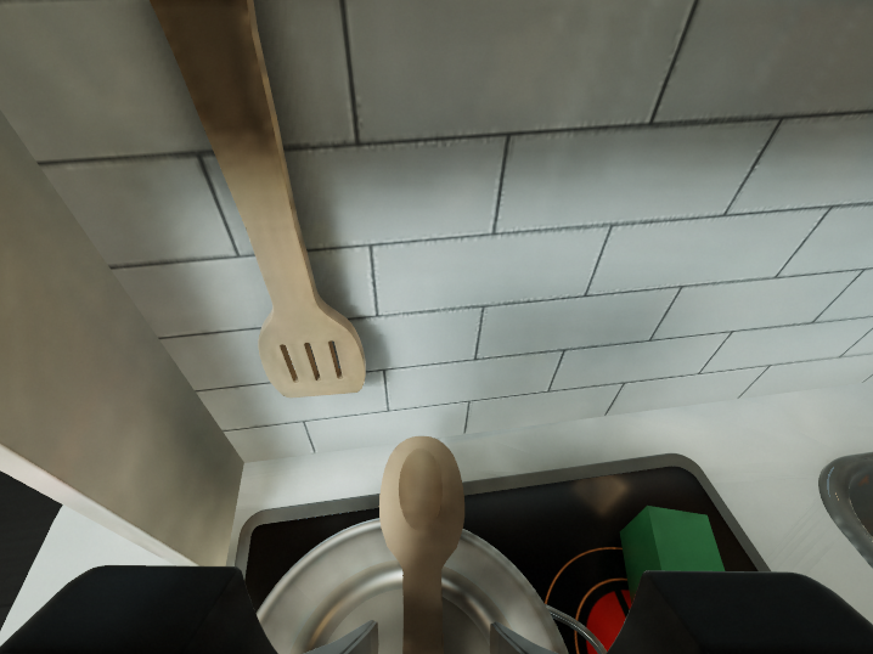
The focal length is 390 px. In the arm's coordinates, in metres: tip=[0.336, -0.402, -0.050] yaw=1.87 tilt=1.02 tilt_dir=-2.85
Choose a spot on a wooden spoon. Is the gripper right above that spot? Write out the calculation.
Wooden spoon: pixel (435, 503)
Spot straight below the gripper: (433, 641)
Error right in the image ≈ 0.002 m
Error up in the image ≈ 0.044 m
Image right, in the arm's axes = (cos(yaw), sin(yaw)) = (cos(1.87), sin(1.87)) = (-0.295, 0.956)
Image up, in the arm's axes = (-sin(yaw), cos(yaw)) = (-0.956, -0.295)
Move = error right * image right + error up * image up = 0.002 * (-0.295, 0.956) + 0.044 * (-0.956, -0.295) = (-0.043, -0.011) m
Target = tip + move = (0.336, -0.402) + (-0.043, -0.011) = (0.293, -0.413) m
Distance to move = sqrt((-0.043)^2 + (-0.011)^2) = 0.044 m
Lined up (within 0.02 m)? 0.044 >= 0.02, so no
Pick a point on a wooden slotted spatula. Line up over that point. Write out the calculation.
Wooden slotted spatula: pixel (253, 136)
Spot straight below the gripper: (433, 641)
Error right in the image ≈ -0.046 m
Error up in the image ≈ 0.088 m
Image right, in the arm's axes = (cos(yaw), sin(yaw)) = (cos(1.87), sin(1.87)) = (-0.295, 0.956)
Image up, in the arm's axes = (-sin(yaw), cos(yaw)) = (-0.956, -0.295)
Move = error right * image right + error up * image up = -0.046 * (-0.295, 0.956) + 0.088 * (-0.956, -0.295) = (-0.071, -0.070) m
Target = tip + move = (0.336, -0.402) + (-0.071, -0.070) = (0.265, -0.472) m
Distance to move = sqrt((-0.071)^2 + (-0.070)^2) = 0.100 m
Lined up already (within 0.02 m)? 0.100 >= 0.02, so no
